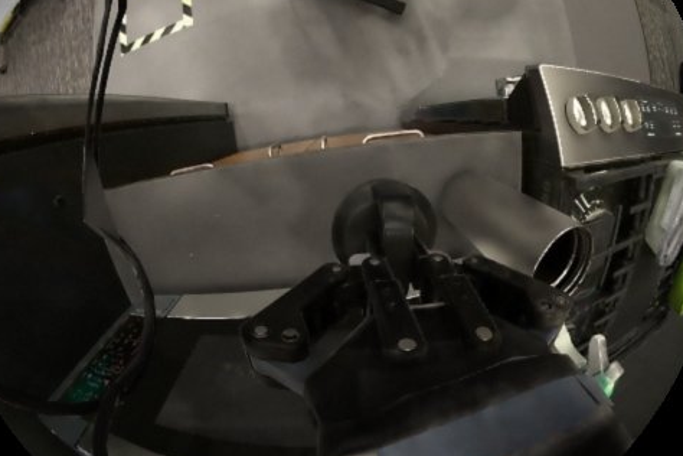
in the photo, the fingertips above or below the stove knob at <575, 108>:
below
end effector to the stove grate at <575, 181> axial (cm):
7.6
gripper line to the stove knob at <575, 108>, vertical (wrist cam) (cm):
up by 11.5
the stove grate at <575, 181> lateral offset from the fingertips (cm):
right by 24.9
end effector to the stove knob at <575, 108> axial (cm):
9.7
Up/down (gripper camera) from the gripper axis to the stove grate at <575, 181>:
up
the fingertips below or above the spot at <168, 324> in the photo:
above
